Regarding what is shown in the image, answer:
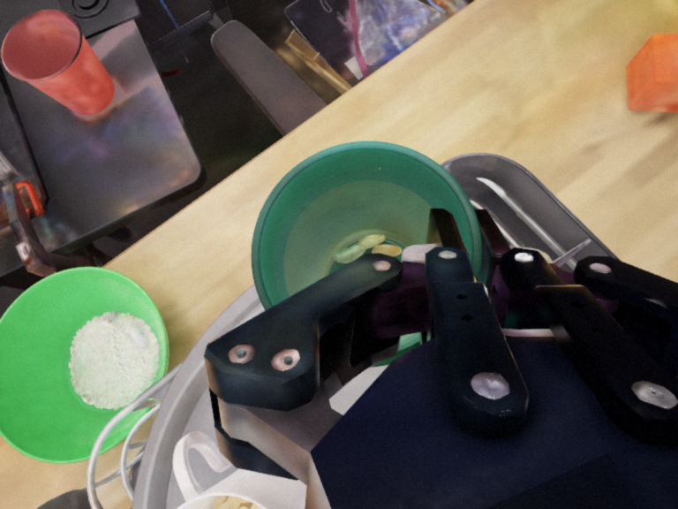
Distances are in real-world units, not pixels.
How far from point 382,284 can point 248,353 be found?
39 mm

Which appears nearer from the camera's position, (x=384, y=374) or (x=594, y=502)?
(x=594, y=502)

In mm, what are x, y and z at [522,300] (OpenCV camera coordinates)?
(45, 11, 111)

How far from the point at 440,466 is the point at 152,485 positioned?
0.913 feet

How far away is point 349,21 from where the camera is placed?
794 millimetres

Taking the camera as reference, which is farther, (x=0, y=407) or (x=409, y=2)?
(x=409, y=2)

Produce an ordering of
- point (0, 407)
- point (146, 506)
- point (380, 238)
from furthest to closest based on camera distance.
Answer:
point (0, 407) > point (146, 506) > point (380, 238)

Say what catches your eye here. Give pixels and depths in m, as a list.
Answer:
- dish rack [92,501]: 0.298 m
- red cup [61,51]: 0.482 m

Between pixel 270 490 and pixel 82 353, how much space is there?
0.989ft

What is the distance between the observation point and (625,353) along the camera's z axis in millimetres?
81

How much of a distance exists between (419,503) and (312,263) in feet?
0.497

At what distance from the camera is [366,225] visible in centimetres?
22.0

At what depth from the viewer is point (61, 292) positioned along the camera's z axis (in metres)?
0.413

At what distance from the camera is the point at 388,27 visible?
2.397 ft

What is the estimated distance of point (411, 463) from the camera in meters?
0.068

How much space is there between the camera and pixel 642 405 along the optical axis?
6.9cm

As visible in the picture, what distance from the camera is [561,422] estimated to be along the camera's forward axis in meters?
0.072

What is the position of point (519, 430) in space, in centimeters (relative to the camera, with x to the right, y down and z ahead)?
(2.9, 2.8, 7.1)
